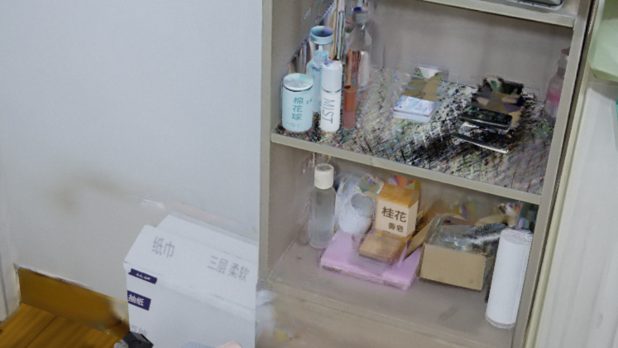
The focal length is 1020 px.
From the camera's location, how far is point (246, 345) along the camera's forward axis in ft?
6.55

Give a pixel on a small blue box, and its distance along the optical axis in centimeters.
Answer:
(406, 104), 172.8 centimeters

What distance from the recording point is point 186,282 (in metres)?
1.97

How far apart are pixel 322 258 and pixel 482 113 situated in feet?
1.36

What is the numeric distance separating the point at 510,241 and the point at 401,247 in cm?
27.4

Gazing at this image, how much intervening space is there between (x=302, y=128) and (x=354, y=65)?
7.05 inches

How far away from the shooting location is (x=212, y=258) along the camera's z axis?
203.4 cm

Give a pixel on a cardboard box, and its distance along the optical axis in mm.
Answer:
[433, 262], 1825 mm

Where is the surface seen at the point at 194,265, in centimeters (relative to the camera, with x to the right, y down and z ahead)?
(-22.6, 18.1, 201.2)

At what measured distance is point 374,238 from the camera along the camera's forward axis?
1908 mm

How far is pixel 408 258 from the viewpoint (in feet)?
6.21

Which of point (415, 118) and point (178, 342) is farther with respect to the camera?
point (178, 342)

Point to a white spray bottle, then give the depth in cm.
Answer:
(334, 70), 162.0 cm

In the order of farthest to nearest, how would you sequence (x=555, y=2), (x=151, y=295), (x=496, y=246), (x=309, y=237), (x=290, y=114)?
(x=151, y=295)
(x=309, y=237)
(x=496, y=246)
(x=290, y=114)
(x=555, y=2)

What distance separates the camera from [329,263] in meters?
1.88

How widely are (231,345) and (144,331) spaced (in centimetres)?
69.5

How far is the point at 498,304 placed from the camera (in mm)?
1739

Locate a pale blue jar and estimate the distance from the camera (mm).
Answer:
[292, 87], 1630 mm

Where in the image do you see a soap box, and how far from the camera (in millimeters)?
(401, 201), 1883 millimeters

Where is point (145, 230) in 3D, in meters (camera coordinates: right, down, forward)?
(-0.338, 0.117, 2.099)

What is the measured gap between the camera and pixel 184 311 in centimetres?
203.8

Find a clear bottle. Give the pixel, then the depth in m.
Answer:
[355, 48], 1.759 m

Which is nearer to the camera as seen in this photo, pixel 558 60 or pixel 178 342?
pixel 558 60
